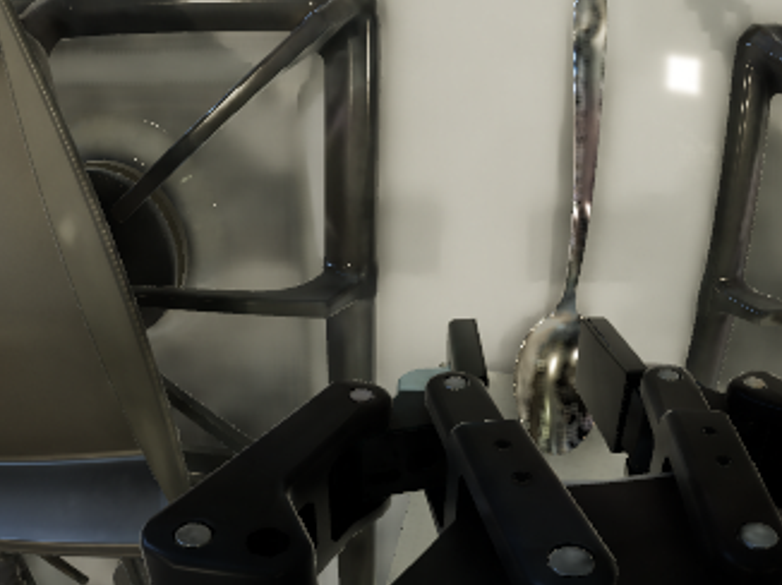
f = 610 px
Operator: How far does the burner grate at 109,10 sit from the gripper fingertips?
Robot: 7.6 inches.
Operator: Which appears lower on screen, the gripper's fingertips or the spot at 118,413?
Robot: The spot at 118,413.
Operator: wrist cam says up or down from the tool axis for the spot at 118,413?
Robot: Down.
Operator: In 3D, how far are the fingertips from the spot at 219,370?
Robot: 7.4 inches.
